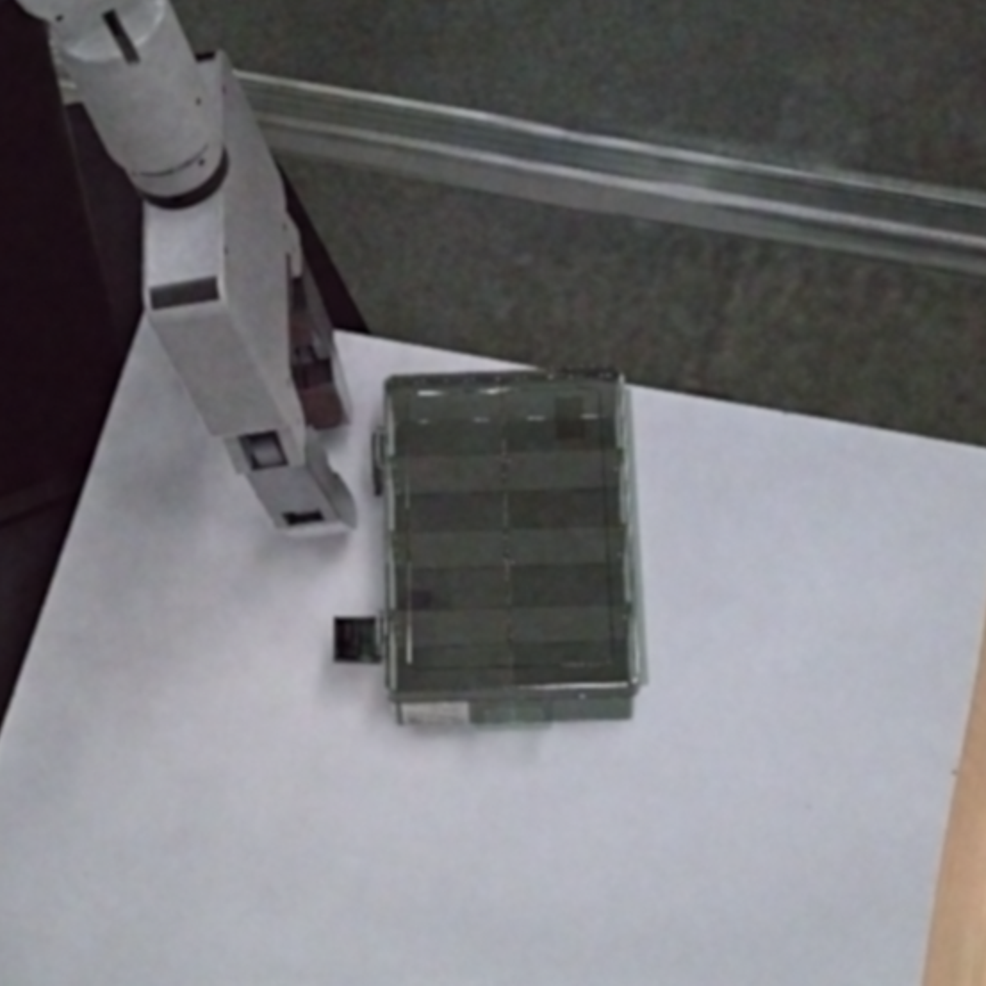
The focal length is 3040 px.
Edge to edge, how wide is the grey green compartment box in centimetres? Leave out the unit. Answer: 14
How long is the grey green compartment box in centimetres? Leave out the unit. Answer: 20
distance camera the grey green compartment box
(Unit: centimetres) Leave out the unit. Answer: 160
